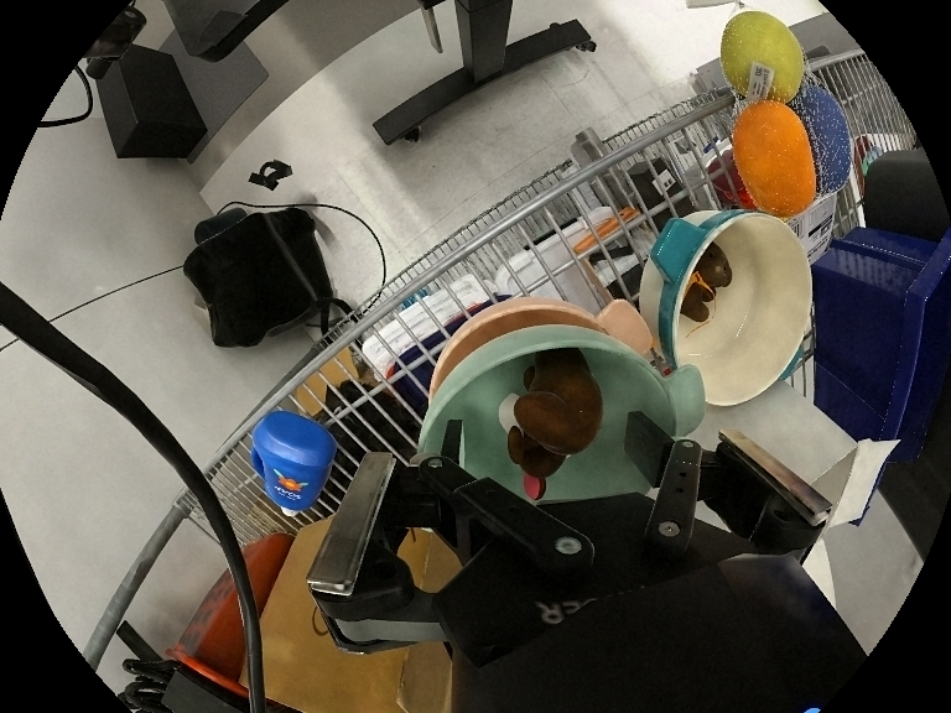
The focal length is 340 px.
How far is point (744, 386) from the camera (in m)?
0.188
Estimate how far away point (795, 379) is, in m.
0.928
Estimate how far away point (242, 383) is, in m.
0.679
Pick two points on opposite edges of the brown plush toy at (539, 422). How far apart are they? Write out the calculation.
Real size ≈ 5.0 cm
Edges: (510, 455), (589, 370)
Size in pixels = √((589 − 510)² + (455 − 370)²) = 116 px
